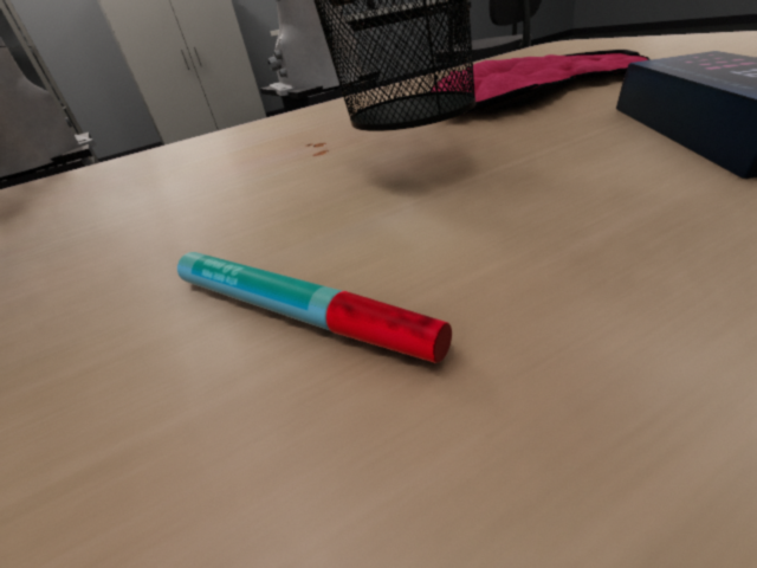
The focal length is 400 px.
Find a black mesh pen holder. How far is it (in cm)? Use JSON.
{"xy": [416, 111], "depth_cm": 25.0}
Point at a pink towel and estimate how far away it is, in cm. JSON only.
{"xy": [510, 84], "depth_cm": 39.2}
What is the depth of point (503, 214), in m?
0.22
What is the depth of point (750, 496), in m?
0.09
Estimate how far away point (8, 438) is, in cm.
14.0
